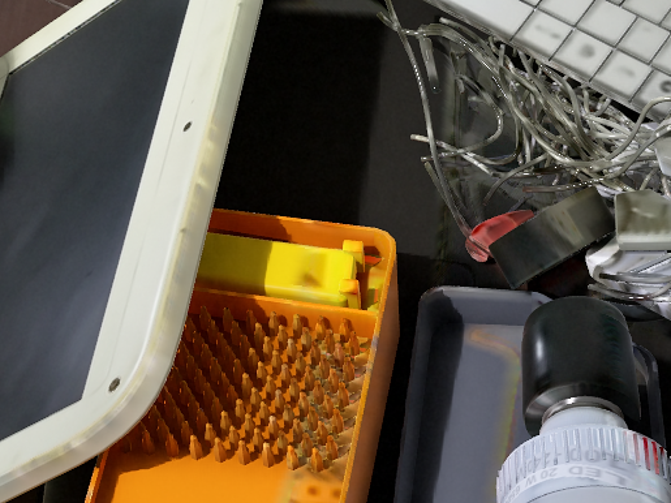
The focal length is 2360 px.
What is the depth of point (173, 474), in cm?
79.0
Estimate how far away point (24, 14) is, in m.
1.113
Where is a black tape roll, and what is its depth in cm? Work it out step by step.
Position in the image: (527, 244)
Endpoints: (499, 267), (607, 205)
Size in pixels = sqrt((607 - 499)^2 + (267 - 205)^2) = 125 px
True size: about 4.4 cm
Distance = focal length * true size / size in pixels = 2360 * 4.4 / 125 = 83.1 cm
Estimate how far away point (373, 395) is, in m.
0.803
